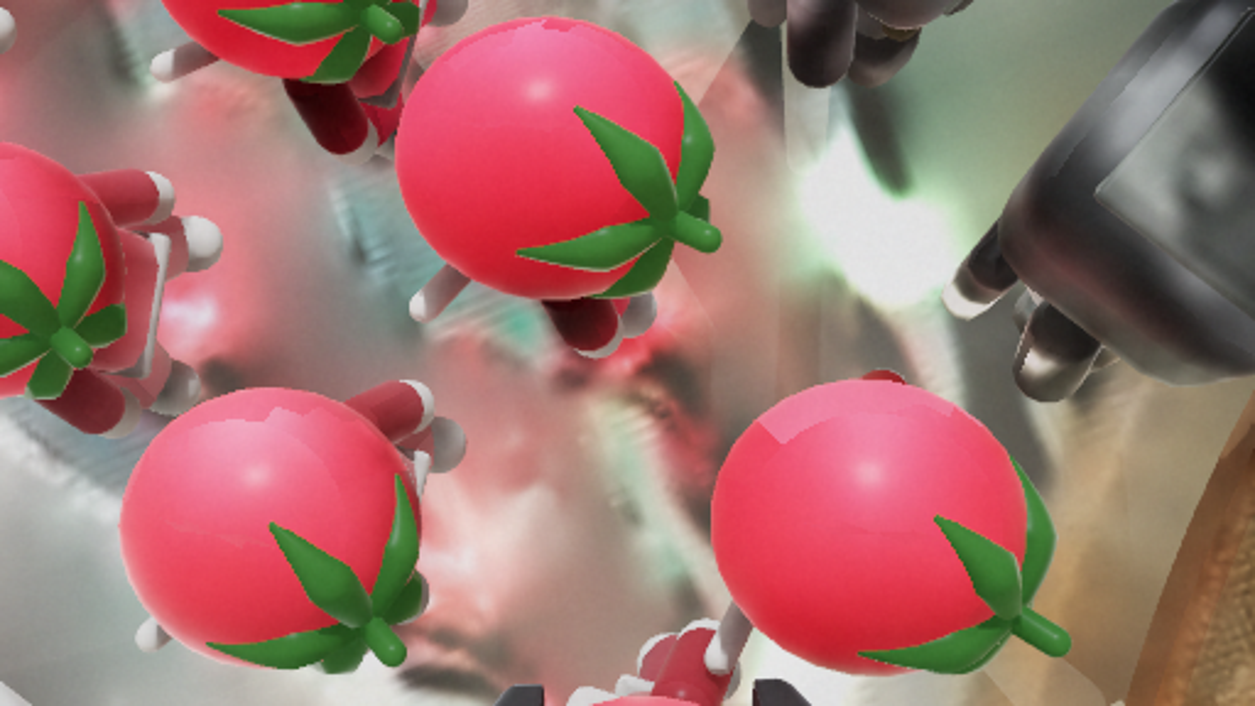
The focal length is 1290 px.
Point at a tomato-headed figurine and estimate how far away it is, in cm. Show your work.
Position in the image: (486, 170)
Edge pixels: (405, 200), (708, 175)
Apparent span = sqrt((708 - 405)**2 + (200 - 175)**2) = 304 px
Actual span ~ 2.7 cm
Distance from the camera = focal length * actual span / apparent span = 1290 * 2.7 / 304 = 11.5 cm
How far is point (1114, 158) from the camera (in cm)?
9.7
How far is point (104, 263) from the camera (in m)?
0.123
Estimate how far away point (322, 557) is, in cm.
10.9
